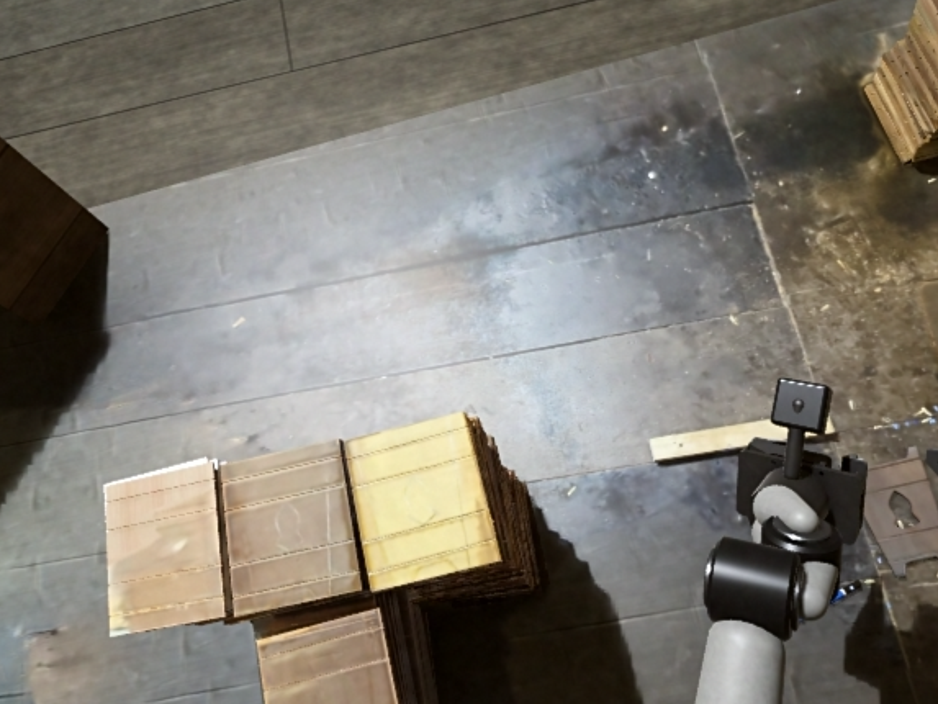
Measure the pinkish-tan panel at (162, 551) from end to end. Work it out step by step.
Physical size: about 13.7 cm
Endpoints: (156, 475), (168, 626)
Size in the image = sqrt((168 - 156)^2 + (626 - 475)^2) = 151 px
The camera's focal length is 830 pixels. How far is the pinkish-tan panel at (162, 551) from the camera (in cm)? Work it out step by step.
Distance from the camera = focal length * physical size / size in the image = 830 * 13.7 / 151 = 75.3 cm
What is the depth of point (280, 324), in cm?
127.3
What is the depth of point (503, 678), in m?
1.029
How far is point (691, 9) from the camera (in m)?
1.347
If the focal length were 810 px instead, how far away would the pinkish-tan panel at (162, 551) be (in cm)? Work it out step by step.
Distance from the camera = focal length * physical size / size in the image = 810 * 13.7 / 151 = 73.5 cm
